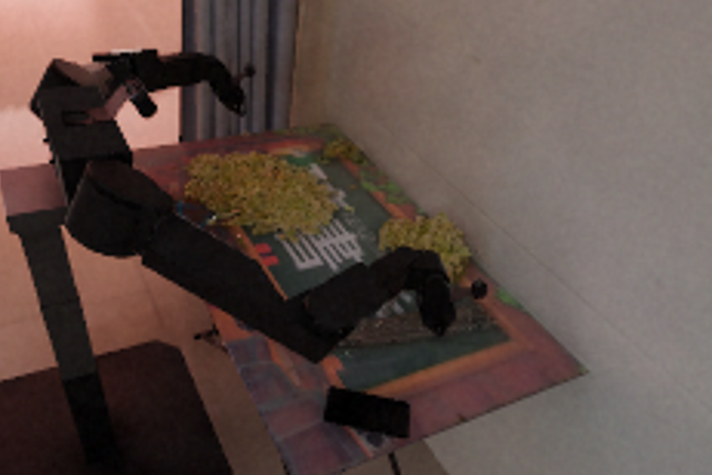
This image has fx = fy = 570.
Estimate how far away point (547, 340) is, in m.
1.292
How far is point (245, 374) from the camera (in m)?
1.142
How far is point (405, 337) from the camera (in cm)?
125.4
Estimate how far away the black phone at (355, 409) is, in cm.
107.4
